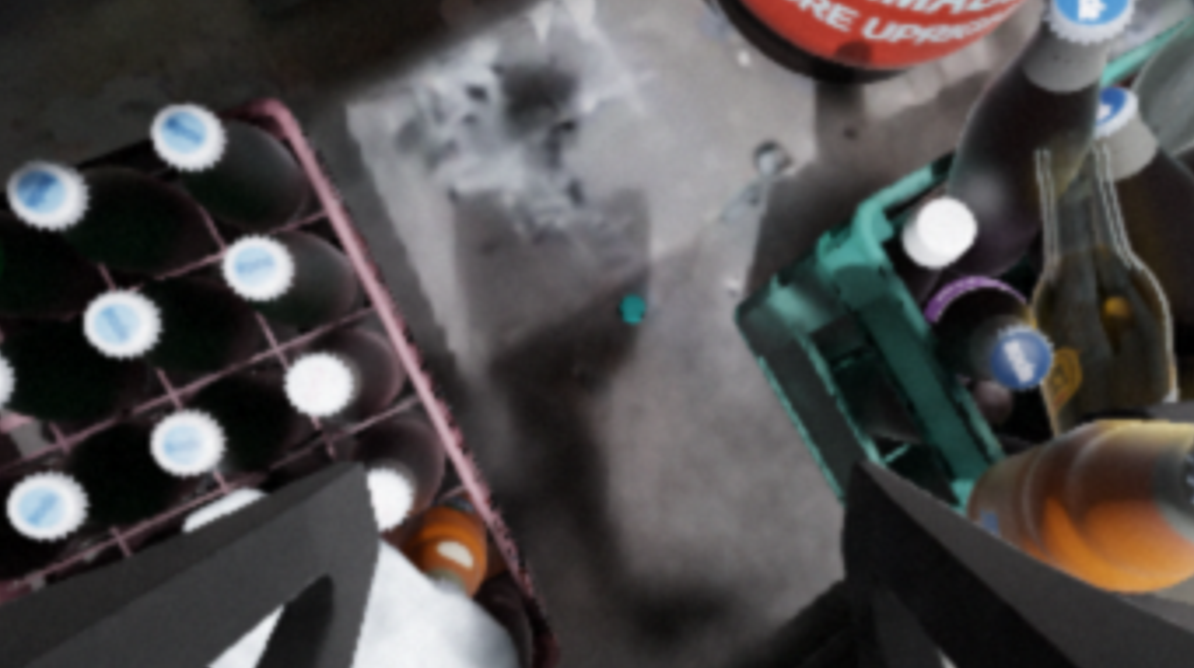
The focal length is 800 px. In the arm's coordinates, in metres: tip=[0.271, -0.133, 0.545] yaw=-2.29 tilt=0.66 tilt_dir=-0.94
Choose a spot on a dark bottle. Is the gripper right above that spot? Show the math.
Dark bottle: at (243, 162)
Where the gripper would land: (543, 477)
Offset right in the image ≈ -0.152 m
Offset up in the image ≈ 0.155 m
Image right, in the arm's axes = (cos(yaw), sin(yaw)) = (cos(-2.29), sin(-2.29)) = (-0.659, -0.752)
Image up, in the arm's axes = (-sin(yaw), cos(yaw)) = (0.752, -0.659)
Move = offset right * image right + offset up * image up = -0.152 * (-0.659, -0.752) + 0.155 * (0.752, -0.659) = (0.217, 0.012) m
Goal = tip + move = (0.271, -0.133) + (0.217, 0.012) = (0.488, -0.121) m
Distance to move = sqrt(0.217^2 + 0.012^2) = 0.217 m
Lined up (within 0.02 m)? 0.217 >= 0.02, so no
